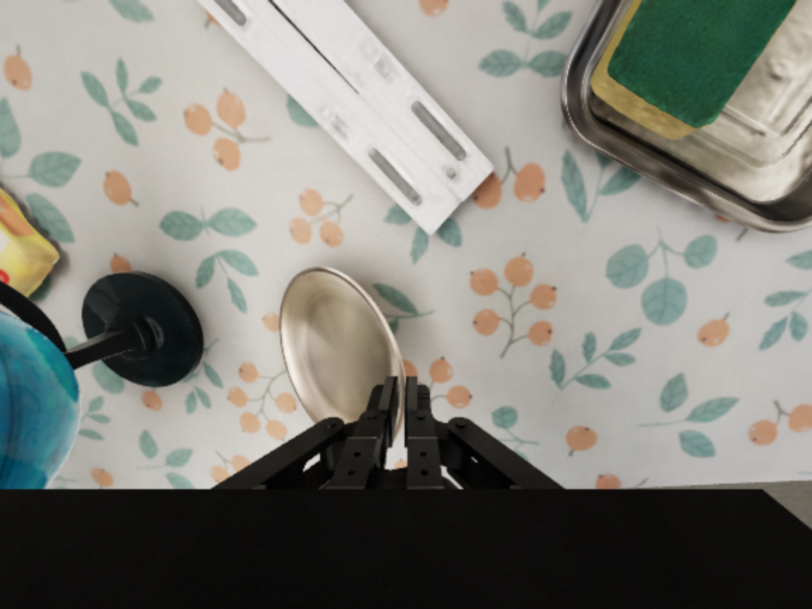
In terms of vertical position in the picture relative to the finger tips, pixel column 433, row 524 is further down.
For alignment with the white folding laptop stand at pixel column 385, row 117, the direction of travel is left.
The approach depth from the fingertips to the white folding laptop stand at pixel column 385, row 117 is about 6.1 centimeters.
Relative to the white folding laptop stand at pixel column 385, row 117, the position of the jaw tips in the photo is lower.
